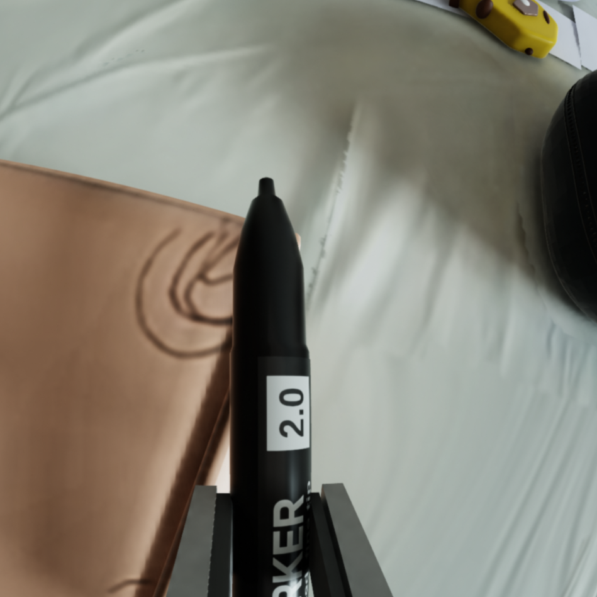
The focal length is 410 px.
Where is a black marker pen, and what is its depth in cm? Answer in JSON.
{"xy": [277, 347], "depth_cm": 7.0}
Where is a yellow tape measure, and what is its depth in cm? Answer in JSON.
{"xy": [485, 3], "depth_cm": 21.9}
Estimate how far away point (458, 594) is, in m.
0.183
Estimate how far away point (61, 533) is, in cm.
9.4
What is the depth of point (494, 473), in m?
0.194
